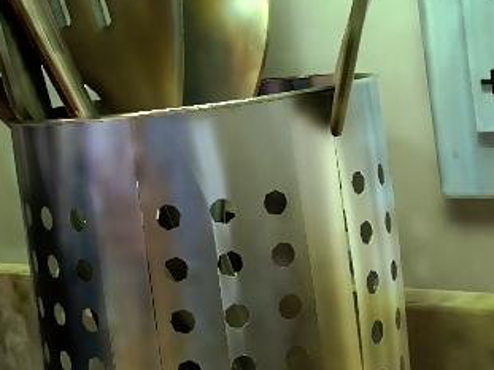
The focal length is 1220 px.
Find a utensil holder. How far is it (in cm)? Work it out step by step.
Location: (323, 366)
Opposite edges: (36, 325), (403, 281)
Apparent span = sqrt((403 - 36)^2 + (325 - 281)^2) = 370 px
Actual span: about 11.4 cm
Distance = focal length * actual span / apparent span = 1220 * 11.4 / 370 = 37.6 cm
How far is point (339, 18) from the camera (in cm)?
45.0
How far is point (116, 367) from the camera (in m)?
0.36
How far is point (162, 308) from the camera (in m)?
0.35
